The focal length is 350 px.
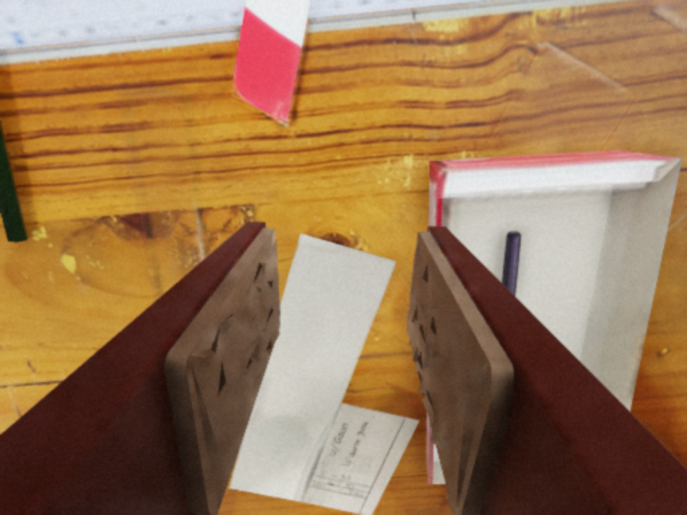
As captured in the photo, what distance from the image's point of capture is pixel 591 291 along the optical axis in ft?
0.61

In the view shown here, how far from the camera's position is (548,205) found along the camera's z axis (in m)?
0.17

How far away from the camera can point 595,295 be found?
188 mm

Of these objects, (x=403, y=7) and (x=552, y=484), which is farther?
(x=403, y=7)

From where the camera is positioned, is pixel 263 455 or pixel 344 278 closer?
pixel 344 278

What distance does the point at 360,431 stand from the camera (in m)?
0.22

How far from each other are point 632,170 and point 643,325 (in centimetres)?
8.3

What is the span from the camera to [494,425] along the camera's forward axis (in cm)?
3.2

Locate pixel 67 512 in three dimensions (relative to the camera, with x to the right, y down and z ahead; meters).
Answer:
(-0.016, 0.015, 0.021)

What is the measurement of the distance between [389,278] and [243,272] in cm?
14.0

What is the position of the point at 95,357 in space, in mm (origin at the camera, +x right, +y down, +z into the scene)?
(-21, 9, 30)

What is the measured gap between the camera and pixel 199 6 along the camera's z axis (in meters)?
0.14

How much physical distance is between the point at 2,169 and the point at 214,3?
117 mm

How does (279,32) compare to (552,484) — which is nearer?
(552,484)

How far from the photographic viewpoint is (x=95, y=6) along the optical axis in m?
0.14

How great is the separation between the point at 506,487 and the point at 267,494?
25.3 cm

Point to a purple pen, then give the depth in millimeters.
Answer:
(513, 235), 168 millimeters

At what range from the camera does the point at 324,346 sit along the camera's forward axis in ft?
0.64
